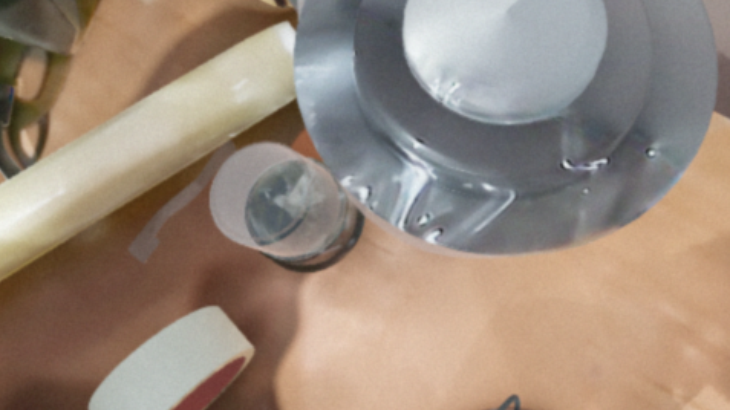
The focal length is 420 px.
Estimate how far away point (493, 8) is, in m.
0.12
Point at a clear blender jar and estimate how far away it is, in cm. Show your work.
Pixel: (415, 92)
Edge pixels: (293, 68), (717, 68)
Size in pixels = 717 − 293 = 424 px
Physical size ≈ 13.9 cm
Distance = focal length × physical size ÷ size in pixels = 420 × 13.9 ÷ 424 = 13.8 cm
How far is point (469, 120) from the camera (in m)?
0.13
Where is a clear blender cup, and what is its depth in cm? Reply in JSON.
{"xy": [299, 190], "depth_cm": 27.6}
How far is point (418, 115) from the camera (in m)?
0.13
